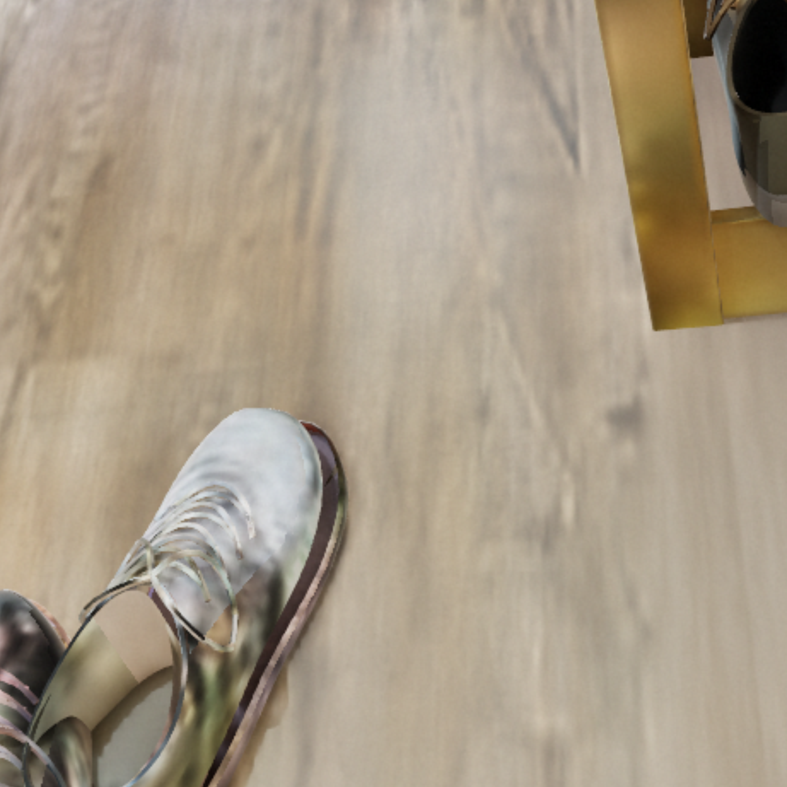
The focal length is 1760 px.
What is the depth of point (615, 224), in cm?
121.5
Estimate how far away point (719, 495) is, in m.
1.055
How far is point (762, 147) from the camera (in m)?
1.021
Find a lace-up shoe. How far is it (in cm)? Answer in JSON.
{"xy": [248, 487], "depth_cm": 107.6}
